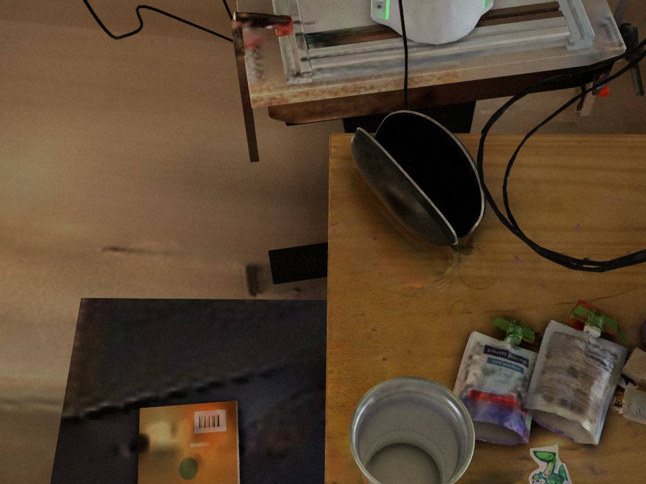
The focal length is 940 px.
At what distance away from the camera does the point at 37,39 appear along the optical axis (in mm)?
2378

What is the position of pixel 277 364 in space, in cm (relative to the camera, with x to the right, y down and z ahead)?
(-7.1, 19.3, 147.8)

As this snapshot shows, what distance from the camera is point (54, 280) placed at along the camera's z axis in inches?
79.56

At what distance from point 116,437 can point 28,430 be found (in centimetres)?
51.1

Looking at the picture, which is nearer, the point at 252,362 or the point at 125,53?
the point at 252,362

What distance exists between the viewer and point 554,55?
1.424 metres

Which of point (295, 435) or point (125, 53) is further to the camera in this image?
point (125, 53)

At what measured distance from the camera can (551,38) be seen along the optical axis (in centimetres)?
140.8

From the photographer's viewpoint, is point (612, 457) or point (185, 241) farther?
point (185, 241)

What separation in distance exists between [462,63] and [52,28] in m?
1.358

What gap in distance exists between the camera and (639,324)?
0.916 meters

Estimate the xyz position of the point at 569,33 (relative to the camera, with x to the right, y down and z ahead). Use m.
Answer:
(0.371, -0.314, 1.412)

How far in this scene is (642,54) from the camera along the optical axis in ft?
2.929

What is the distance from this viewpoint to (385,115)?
2.122 m

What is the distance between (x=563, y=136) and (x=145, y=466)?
778 millimetres

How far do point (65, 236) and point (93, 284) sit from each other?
145mm

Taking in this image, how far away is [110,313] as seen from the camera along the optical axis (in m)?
1.527
